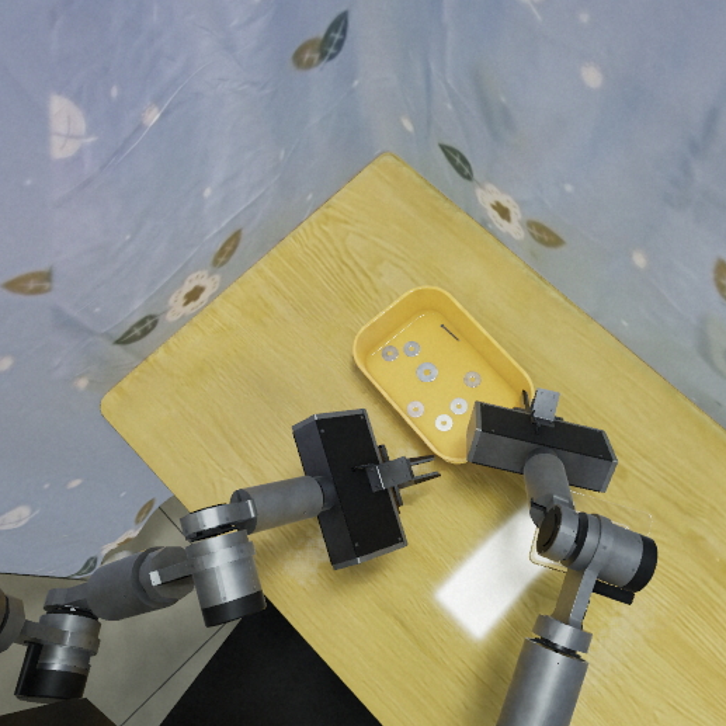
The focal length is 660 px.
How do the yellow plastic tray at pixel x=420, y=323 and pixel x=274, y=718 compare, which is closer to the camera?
the yellow plastic tray at pixel x=420, y=323

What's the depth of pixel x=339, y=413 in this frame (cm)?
71.2 cm

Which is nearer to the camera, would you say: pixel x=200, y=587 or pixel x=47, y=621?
pixel x=200, y=587

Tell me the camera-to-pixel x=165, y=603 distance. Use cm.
63.2 cm

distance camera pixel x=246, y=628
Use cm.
124.6 cm

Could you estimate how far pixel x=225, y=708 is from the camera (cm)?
119.7 cm

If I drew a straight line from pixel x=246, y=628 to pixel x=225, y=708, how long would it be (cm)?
14.7 cm

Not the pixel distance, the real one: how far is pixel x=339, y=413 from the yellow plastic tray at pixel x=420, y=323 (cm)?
30.8 cm

